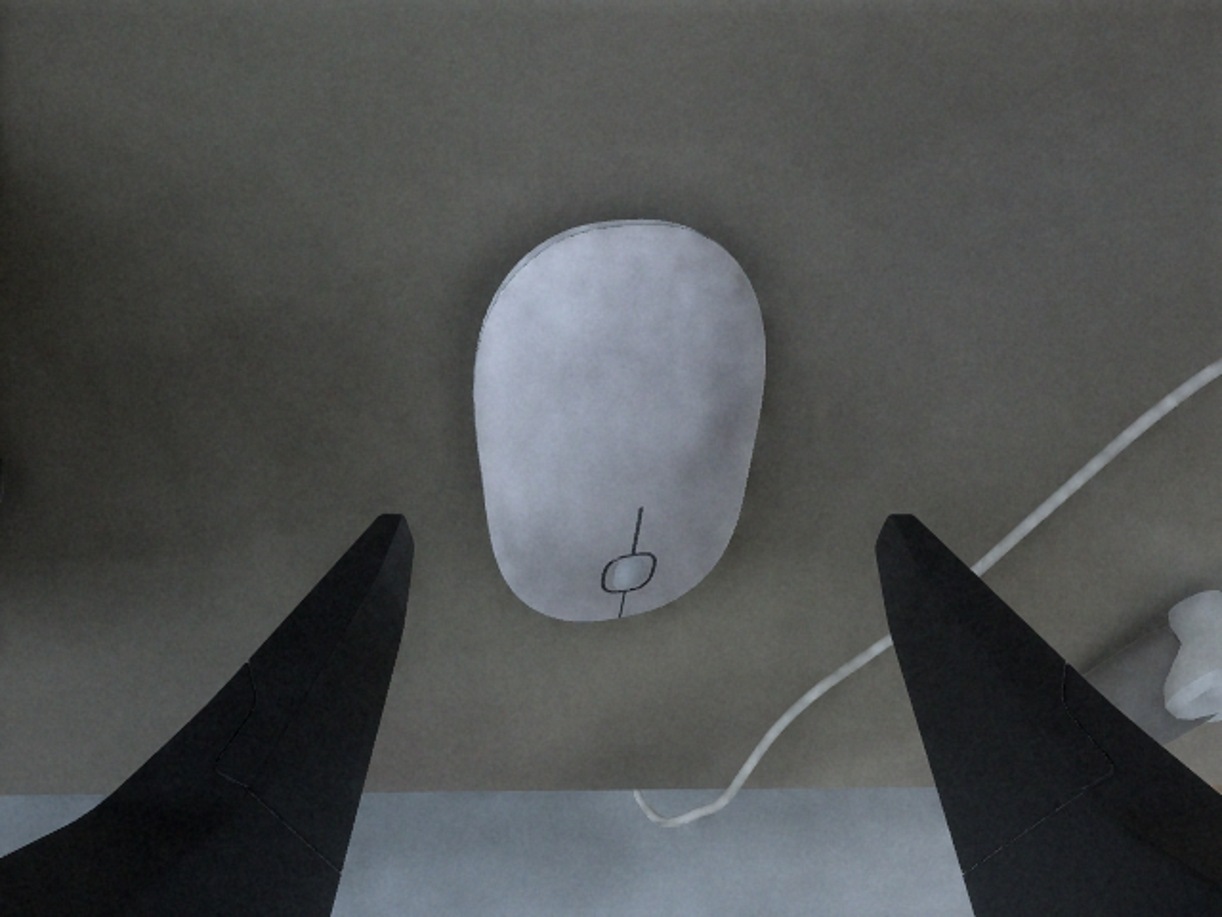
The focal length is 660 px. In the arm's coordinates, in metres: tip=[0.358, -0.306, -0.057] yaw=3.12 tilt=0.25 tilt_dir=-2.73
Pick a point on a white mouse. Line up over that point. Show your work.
White mouse: at (589, 386)
Spot straight below the gripper: (637, 511)
Error right in the image ≈ -0.009 m
Error up in the image ≈ 0.029 m
Image right, in the arm's axes = (cos(yaw), sin(yaw)) = (cos(3.12), sin(3.12)) = (-1.000, 0.022)
Image up, in the arm's axes = (-sin(yaw), cos(yaw)) = (-0.022, -1.000)
Move = error right × image right + error up × image up = -0.009 × (-1.000, 0.022) + 0.029 × (-0.022, -1.000) = (0.008, -0.029) m
Goal = tip + move = (0.358, -0.306) + (0.008, -0.029) = (0.366, -0.335) m
Distance to move = √(0.008² + (-0.029)²) = 0.030 m
Already lined up (within 0.02 m)? 0.030 ≥ 0.02, so no
